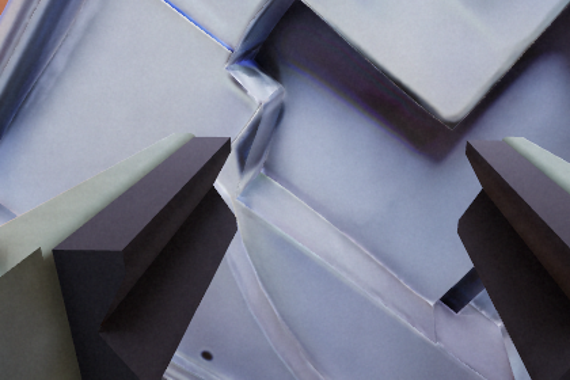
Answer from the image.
required TCP move to reach the point at (523, 38)	6.2 centimetres right, then 2.7 centimetres up, then 7.4 centimetres forward
the point at (78, 49) vertical offset from gripper line, gripper frame	2.3 centimetres up
the point at (78, 49) forward offset from the gripper tips along the tool axis	7.5 centimetres
the point at (78, 49) offset left or right of the jaws	9.6 centimetres left
